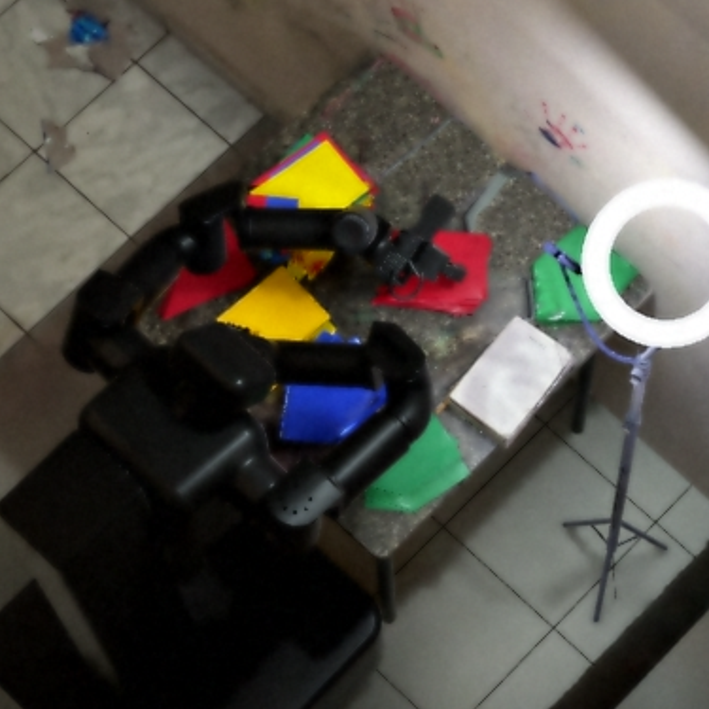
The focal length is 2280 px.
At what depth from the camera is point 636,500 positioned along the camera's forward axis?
15.823 feet

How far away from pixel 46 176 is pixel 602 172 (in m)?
1.614

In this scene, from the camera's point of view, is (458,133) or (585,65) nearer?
(585,65)

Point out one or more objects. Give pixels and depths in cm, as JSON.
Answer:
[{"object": "thick white book", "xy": [536, 365], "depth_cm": 410.3}, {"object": "ring lamp stand", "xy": [611, 214], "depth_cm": 365.5}]

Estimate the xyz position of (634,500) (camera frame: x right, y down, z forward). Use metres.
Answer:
(0.594, 0.309, 4.823)

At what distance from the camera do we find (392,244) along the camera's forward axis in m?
3.923

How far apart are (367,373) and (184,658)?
33.99 inches

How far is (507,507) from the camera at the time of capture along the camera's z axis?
190.05 inches

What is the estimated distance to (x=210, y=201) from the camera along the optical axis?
3.901 meters

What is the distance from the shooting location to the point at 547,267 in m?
4.168

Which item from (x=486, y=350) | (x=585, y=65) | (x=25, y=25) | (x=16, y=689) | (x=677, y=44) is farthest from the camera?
(x=25, y=25)

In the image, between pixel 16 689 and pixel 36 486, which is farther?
pixel 16 689

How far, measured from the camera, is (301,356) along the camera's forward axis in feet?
12.335

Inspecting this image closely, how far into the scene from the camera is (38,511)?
3.465m

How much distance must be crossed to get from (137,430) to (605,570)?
1.357 metres

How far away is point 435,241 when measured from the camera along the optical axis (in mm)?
4201

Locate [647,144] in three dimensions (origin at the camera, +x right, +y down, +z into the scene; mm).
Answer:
(486, -349, 3774)

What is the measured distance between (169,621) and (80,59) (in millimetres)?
1698
